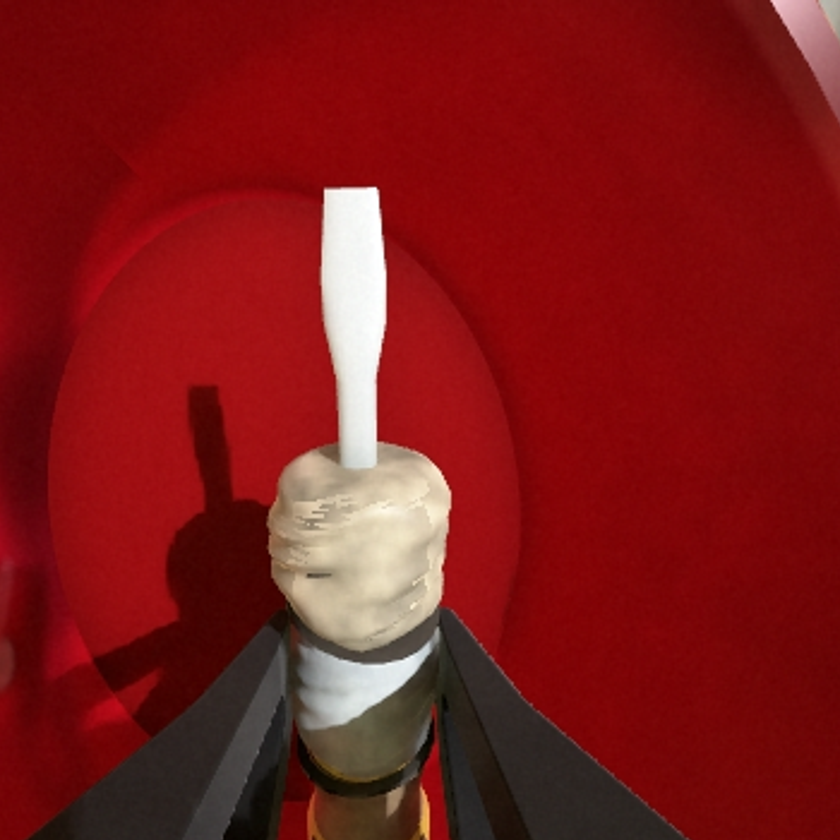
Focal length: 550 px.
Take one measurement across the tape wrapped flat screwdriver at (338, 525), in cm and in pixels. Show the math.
Actual size ~ 2.7 cm
Edge pixels: (269, 521), (448, 532)
Apparent size = sqrt((448 - 269)**2 + (532 - 521)**2) = 179 px
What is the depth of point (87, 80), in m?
0.08
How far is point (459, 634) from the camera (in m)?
0.09
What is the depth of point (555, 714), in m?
0.14
